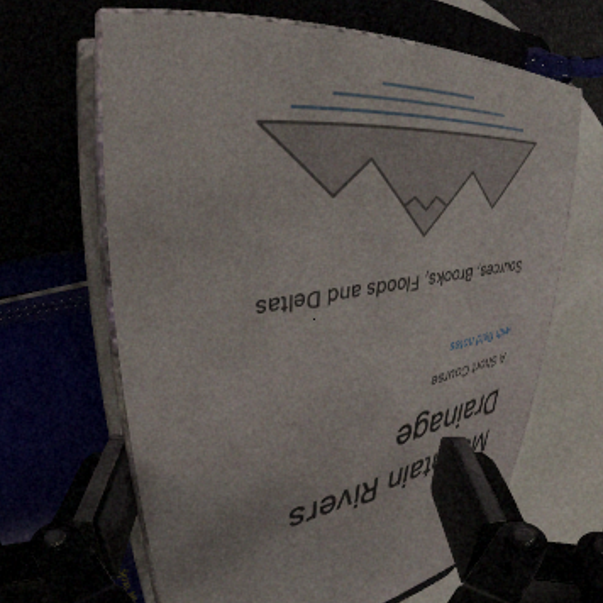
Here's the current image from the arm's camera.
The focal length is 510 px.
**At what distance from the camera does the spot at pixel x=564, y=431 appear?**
433 mm.

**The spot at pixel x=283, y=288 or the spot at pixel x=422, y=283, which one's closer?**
The spot at pixel x=283, y=288.

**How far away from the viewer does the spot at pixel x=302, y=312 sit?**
139 mm.

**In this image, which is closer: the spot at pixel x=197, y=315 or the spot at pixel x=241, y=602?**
The spot at pixel x=197, y=315.

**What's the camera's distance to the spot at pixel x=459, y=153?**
151 mm.

